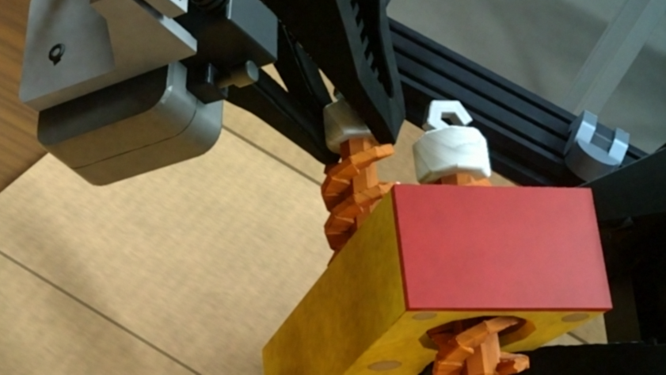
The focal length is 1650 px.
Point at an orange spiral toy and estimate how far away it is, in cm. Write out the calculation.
Position in the image: (439, 143)
Edges: (413, 143), (486, 143)
Size in the image = 486 - 413 = 73 px
True size ≈ 1.9 cm
Distance from the camera = focal length * true size / size in the image = 1650 * 1.9 / 73 = 42.9 cm
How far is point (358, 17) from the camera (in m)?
0.49
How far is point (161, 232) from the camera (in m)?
0.60
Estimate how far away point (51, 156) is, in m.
0.61
